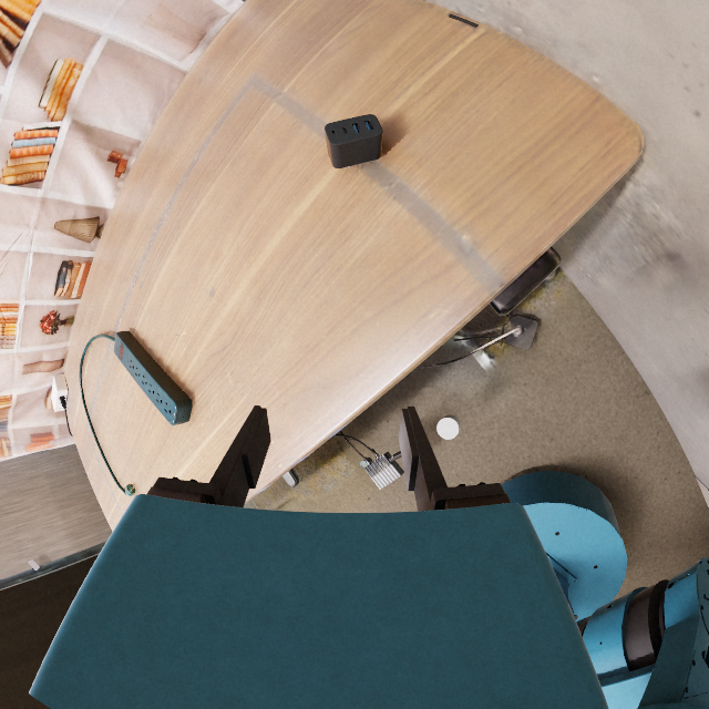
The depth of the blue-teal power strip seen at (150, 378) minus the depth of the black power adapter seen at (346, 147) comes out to 222 millimeters.
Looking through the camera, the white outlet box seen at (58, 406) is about 924 millimeters away.
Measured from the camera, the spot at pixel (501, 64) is 249 millimeters away.
